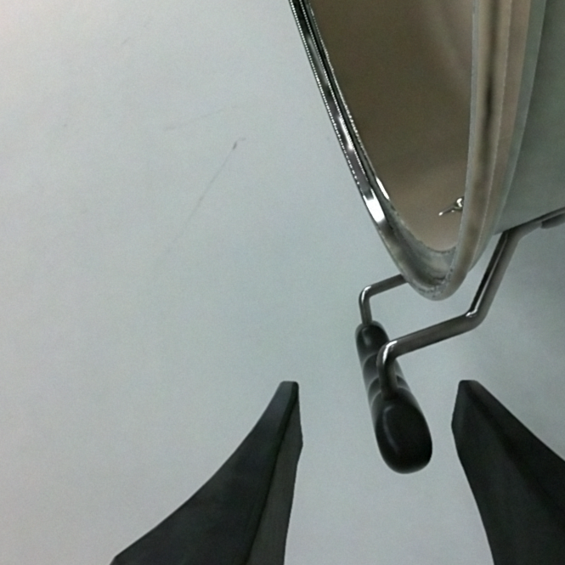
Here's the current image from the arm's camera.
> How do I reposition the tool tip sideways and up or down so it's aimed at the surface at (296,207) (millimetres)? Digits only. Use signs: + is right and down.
[-42, -22]
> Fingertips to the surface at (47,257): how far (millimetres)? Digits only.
280
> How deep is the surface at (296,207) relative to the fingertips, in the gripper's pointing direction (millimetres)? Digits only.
165
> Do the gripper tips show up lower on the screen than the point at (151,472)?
no
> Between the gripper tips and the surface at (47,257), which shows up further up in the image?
the surface at (47,257)
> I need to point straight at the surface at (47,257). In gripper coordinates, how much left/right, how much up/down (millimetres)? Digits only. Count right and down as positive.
[-222, 15]
